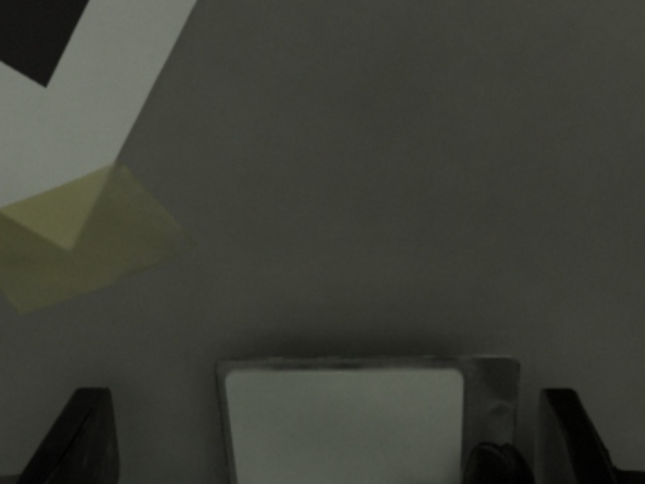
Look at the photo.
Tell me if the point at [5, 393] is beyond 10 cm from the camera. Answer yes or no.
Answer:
Yes.
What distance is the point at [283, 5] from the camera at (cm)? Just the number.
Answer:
18.0
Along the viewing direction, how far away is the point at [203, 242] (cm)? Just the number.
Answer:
19.9
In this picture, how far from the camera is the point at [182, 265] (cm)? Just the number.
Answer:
20.1
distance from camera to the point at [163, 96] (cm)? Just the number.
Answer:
18.9
